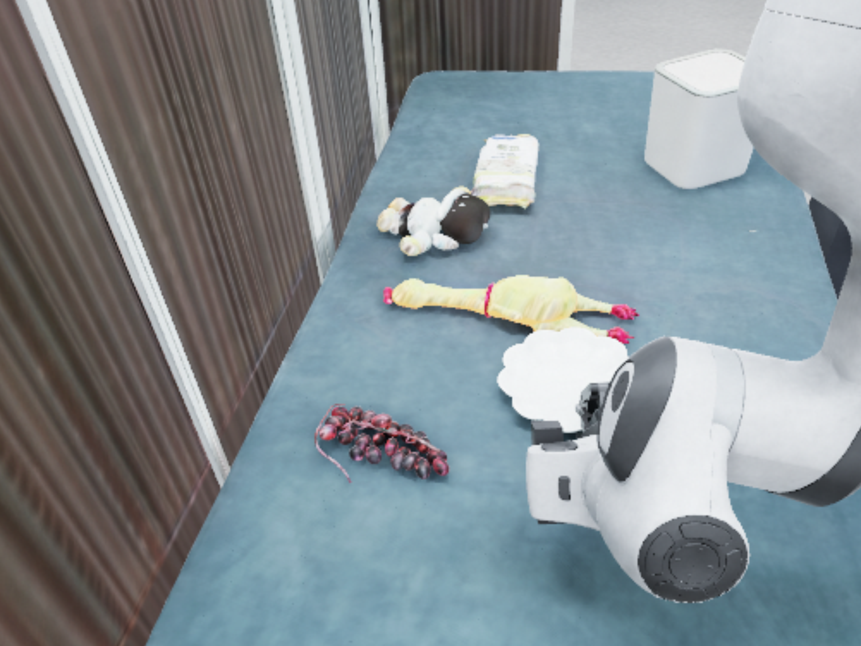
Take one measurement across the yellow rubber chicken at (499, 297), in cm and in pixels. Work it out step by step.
Physical size ≈ 30.8 cm
Edge pixels: (400, 284), (632, 316)
Size in the image = √((632 − 400)² + (316 − 284)²) = 234 px
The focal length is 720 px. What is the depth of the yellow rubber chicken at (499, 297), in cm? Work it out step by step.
Depth = focal length × physical size ÷ size in the image = 720 × 30.8 ÷ 234 = 94.8 cm
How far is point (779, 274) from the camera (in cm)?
98.9
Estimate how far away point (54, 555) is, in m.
0.695
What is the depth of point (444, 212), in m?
1.073
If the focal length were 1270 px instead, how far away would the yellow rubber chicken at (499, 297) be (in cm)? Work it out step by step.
Depth = focal length × physical size ÷ size in the image = 1270 × 30.8 ÷ 234 = 167.2 cm
